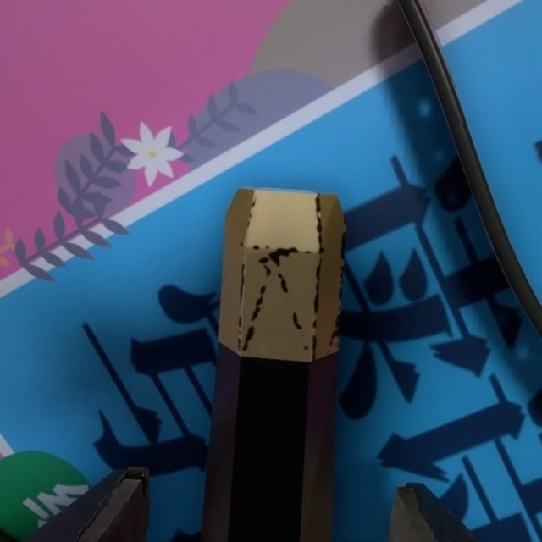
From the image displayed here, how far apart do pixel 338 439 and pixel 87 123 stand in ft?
0.240

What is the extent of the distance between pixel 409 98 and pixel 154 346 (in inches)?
2.50

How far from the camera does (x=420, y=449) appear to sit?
116mm

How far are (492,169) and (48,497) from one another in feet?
0.350

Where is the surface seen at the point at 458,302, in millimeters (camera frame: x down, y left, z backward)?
(6, -33, -109)

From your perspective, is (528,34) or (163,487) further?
(163,487)

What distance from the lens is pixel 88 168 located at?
0.109 meters

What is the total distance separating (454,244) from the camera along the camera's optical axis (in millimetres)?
107

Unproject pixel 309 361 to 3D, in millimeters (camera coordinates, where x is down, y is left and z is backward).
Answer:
(14, -6, -94)

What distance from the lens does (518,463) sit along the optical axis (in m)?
0.115

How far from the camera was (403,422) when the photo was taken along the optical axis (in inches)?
4.52

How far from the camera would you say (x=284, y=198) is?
0.093 m

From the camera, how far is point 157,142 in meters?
0.107

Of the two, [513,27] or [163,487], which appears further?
[163,487]

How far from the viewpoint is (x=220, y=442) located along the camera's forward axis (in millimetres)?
101

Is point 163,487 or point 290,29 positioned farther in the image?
point 163,487

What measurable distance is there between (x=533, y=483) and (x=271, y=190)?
0.246ft
